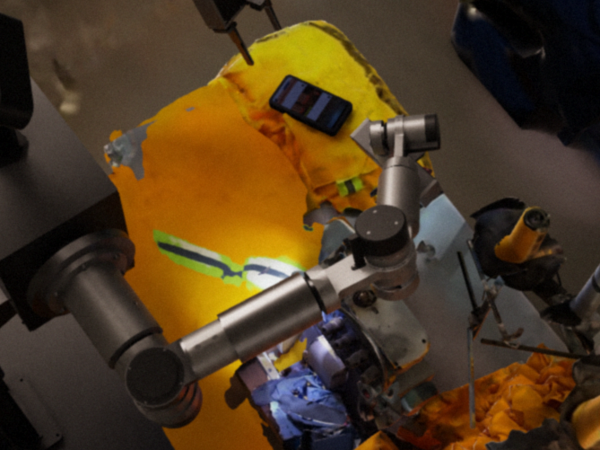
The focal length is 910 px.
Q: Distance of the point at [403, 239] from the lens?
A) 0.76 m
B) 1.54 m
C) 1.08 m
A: C
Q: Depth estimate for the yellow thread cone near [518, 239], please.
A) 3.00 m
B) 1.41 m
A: B
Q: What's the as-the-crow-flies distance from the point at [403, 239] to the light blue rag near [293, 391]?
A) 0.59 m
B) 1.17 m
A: A
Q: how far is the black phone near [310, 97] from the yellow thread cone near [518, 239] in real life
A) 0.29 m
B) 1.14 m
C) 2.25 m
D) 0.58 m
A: D
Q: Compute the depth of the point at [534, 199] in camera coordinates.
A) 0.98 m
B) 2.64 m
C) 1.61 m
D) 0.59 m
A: B
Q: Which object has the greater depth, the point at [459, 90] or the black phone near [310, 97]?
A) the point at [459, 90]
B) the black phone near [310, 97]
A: A
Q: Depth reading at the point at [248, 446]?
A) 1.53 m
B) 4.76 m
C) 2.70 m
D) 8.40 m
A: A
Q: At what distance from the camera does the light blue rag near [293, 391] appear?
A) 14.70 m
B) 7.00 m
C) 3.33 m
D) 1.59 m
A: D
